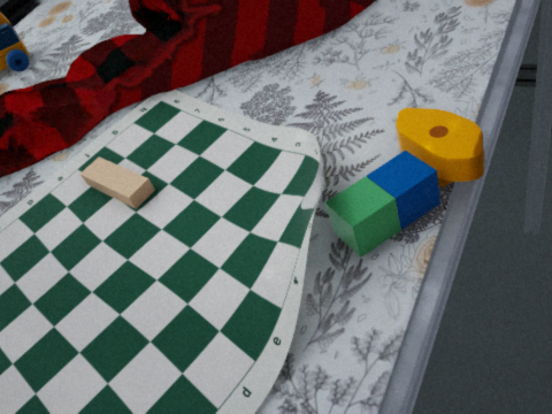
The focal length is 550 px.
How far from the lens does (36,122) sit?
1.837 feet

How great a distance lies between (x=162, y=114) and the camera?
562 mm

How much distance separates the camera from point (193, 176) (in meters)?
0.479

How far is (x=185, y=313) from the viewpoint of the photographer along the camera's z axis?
38.3cm

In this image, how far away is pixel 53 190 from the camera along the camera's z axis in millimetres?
523

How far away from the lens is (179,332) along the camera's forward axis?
37.2 cm

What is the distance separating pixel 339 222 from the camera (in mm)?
373

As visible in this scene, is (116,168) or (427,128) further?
(116,168)

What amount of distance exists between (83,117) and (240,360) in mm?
346

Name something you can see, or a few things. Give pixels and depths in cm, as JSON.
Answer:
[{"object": "small tan wooden block", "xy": [142, 188], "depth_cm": 47.0}]

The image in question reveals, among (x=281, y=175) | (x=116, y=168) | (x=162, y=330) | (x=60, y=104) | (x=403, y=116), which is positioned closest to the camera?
(x=162, y=330)

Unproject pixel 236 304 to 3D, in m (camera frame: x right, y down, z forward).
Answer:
(-0.027, 0.066, 0.375)

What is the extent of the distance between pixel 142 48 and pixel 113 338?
1.006 feet

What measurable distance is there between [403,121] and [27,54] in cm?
55.3

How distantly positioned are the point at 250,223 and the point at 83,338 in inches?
5.78

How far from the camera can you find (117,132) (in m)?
0.560

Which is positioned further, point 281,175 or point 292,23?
point 292,23

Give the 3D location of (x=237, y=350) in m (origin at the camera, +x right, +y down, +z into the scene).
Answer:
(-0.025, 0.091, 0.351)
